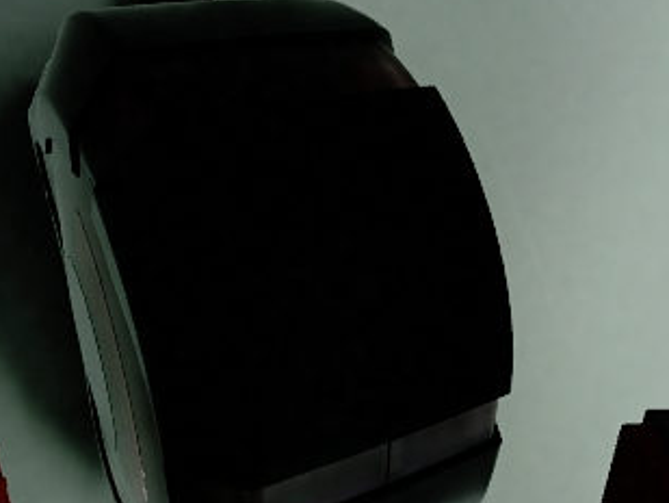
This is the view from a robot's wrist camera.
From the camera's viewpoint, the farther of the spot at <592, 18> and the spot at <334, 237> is the spot at <592, 18>.
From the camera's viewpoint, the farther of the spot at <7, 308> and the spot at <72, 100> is the spot at <7, 308>.
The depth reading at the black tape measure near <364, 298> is 7 cm.
